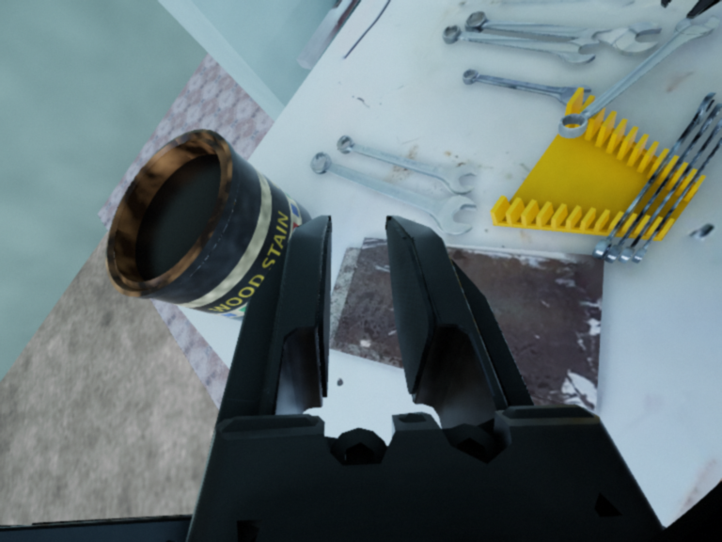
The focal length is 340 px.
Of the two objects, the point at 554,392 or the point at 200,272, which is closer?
the point at 554,392

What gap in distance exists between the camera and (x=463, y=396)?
0.060 meters

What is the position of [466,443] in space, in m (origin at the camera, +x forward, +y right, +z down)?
(0.032, 0.010, 0.016)

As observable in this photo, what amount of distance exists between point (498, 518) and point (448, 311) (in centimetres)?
3.8

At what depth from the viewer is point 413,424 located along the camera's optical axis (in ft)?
0.098

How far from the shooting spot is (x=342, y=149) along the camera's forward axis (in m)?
0.371

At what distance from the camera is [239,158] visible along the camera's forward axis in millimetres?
283

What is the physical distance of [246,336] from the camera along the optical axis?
6.3cm

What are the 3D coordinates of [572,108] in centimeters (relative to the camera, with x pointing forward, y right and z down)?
(25.9, 16.2, -12.4)

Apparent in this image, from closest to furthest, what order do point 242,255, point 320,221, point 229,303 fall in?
point 320,221 → point 242,255 → point 229,303

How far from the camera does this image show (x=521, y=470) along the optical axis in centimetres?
2.7

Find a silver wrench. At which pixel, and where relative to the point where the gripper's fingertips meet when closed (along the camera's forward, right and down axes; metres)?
(683, 30), offset (0.142, 0.238, -0.161)

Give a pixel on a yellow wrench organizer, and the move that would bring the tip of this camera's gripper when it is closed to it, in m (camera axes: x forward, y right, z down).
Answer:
(572,168), offset (0.154, 0.163, -0.063)

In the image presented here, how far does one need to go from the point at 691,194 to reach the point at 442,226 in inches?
6.27

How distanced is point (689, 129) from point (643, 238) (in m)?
0.077

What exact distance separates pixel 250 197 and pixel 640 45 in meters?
0.328

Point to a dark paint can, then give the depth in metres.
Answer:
[211,221], 0.251 metres

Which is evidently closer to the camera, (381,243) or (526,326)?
(526,326)

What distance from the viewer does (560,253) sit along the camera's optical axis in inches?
9.51

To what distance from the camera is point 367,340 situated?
0.946 ft
